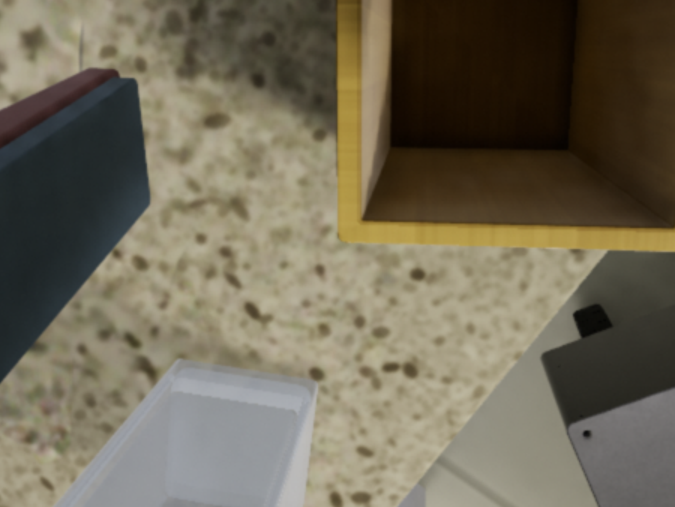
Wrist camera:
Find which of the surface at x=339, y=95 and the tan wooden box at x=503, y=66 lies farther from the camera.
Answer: Comparing how far the surface at x=339, y=95 and the tan wooden box at x=503, y=66 are from the camera, the farther is the tan wooden box at x=503, y=66.
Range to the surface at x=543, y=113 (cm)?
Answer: The estimated depth of the surface at x=543, y=113 from the camera is 27.8 centimetres.
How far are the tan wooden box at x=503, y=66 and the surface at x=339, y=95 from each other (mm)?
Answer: The 3D distance between the tan wooden box at x=503, y=66 and the surface at x=339, y=95 comes to 139 millimetres.
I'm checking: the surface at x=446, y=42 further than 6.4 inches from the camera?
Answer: yes
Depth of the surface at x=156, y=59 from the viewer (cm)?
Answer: The surface at x=156, y=59 is at a depth of 30.2 centimetres.
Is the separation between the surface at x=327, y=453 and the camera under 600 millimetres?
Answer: yes
